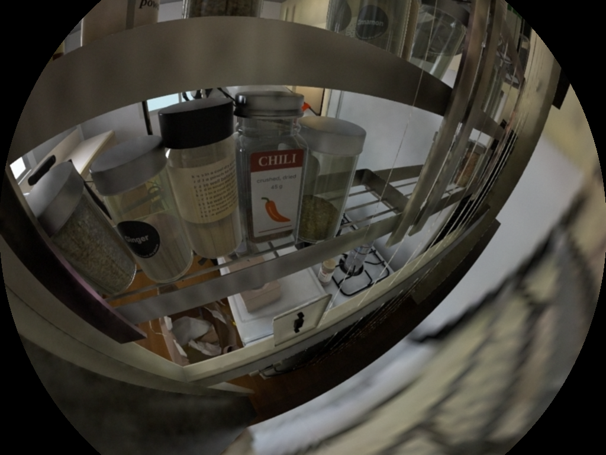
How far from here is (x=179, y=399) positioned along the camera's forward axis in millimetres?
235

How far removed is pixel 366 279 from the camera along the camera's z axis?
2.486ft

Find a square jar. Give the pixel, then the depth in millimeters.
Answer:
[260,146], 100 millimeters

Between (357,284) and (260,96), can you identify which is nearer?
(260,96)

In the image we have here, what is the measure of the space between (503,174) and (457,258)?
679 millimetres

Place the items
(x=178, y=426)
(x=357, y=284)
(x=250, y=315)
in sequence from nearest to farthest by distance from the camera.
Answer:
(x=178, y=426), (x=250, y=315), (x=357, y=284)

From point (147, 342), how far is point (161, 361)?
1544 mm

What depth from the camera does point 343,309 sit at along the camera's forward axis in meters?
0.346

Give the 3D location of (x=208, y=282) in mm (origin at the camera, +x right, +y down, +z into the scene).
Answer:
(-56, 33, 113)

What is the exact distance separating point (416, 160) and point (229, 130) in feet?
2.228

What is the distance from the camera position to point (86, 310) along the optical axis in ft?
0.221

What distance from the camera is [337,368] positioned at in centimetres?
122.8

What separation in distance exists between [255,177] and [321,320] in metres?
0.291

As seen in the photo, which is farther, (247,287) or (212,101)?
(247,287)

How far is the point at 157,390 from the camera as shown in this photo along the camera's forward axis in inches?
7.35

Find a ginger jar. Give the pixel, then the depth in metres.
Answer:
(142, 222), 0.085 metres

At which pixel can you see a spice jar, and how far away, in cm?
(219,227), 12.7 cm

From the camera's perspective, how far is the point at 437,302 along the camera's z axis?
1.669 meters

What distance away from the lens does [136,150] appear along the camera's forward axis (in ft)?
0.245

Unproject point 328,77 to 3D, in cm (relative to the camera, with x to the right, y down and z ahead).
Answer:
(1.0, -5.8, 6.7)
